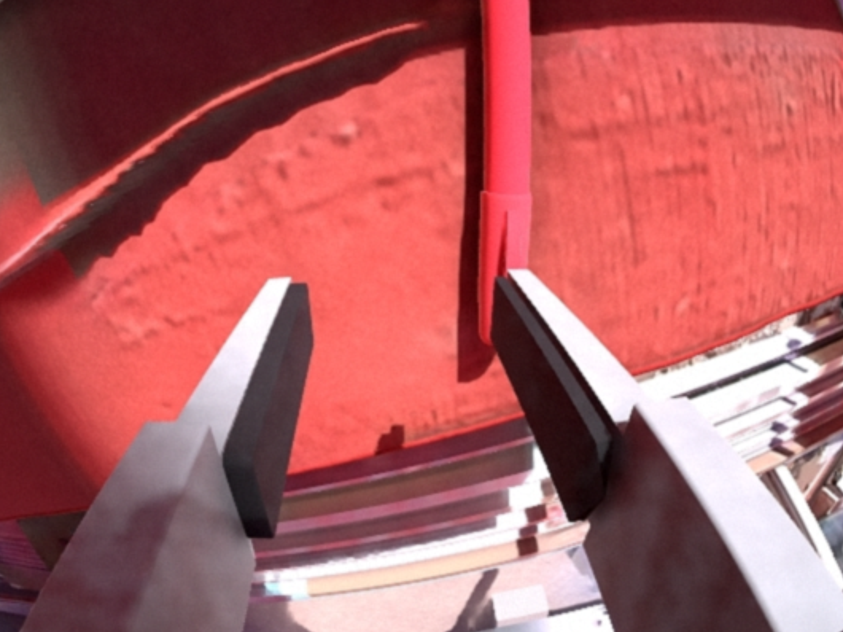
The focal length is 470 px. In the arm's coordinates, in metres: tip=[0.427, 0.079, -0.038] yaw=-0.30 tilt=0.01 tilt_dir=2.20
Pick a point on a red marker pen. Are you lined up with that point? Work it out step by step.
Red marker pen: pixel (511, 7)
Spot straight below the gripper: (392, 242)
Gap right in the picture ≈ 0.028 m
Gap up in the picture ≈ 0.059 m
Picture right, in the arm's axes = (cos(yaw), sin(yaw)) = (cos(-0.30), sin(-0.30)) = (0.955, -0.296)
Picture up, in the arm's axes = (-sin(yaw), cos(yaw)) = (0.296, 0.955)
Move = gap right × picture right + gap up × picture up = 0.028 × (0.955, -0.296) + 0.059 × (0.296, 0.955) = (0.044, 0.048) m
Target = tip + move = (0.427, 0.079) + (0.044, 0.048) = (0.471, 0.127) m
Distance to move = √(0.044² + 0.048²) = 0.065 m
Lined up (within 0.02 m)? 0.065 ≥ 0.02, so no
